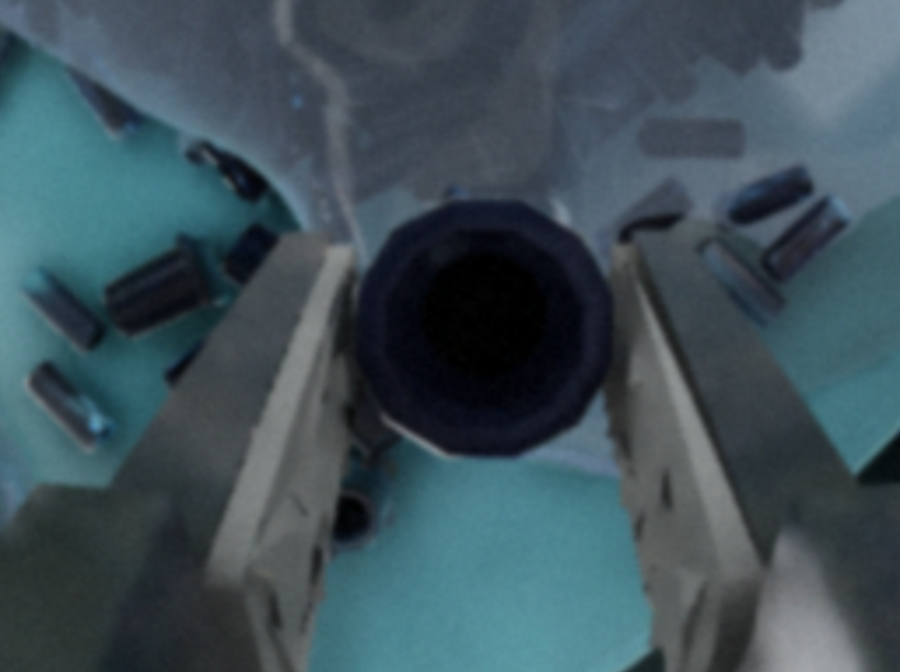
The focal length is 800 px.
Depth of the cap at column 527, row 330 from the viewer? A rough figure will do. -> 9 centimetres
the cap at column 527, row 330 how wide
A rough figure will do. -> 2 centimetres
